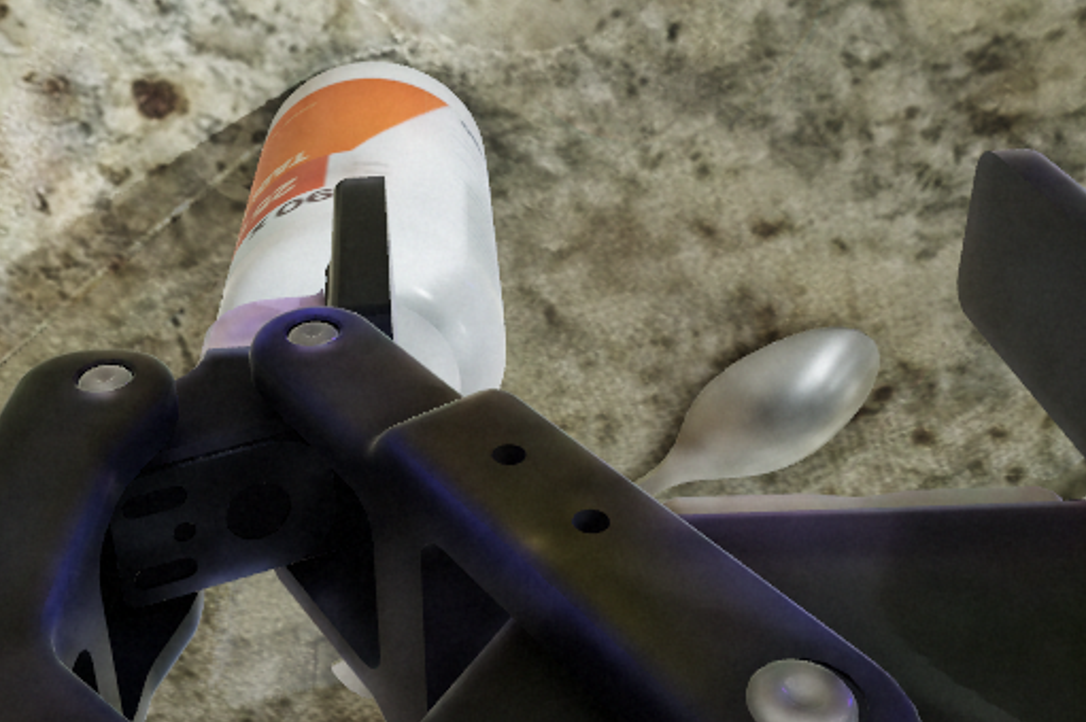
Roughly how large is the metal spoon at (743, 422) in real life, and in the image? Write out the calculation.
Physical size ≈ 6.1 cm
Endpoints: (656, 466), (879, 354)
Apparent size = √((879 - 656)² + (466 - 354)²) = 250 px
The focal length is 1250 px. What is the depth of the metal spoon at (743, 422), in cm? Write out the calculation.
Distance from the camera = focal length · physical size / apparent size = 1250 · 6.1 / 250 = 30.5 cm
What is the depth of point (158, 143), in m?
0.29
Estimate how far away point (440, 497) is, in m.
0.09
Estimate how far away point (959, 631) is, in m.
0.08
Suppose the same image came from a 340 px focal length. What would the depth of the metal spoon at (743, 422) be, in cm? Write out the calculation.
Distance from the camera = focal length · physical size / apparent size = 340 · 6.1 / 250 = 8.3 cm
